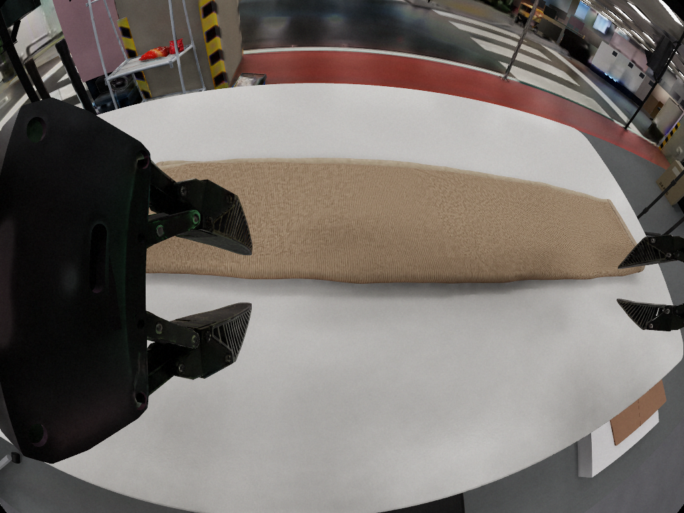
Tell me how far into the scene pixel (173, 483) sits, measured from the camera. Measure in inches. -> 6.7
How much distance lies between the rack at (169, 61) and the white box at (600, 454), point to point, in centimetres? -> 297.3
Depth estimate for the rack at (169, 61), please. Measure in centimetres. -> 120.6
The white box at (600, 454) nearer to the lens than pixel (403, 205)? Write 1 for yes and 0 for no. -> 0
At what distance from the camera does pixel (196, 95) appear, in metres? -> 0.428
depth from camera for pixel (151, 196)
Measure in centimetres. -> 9.3
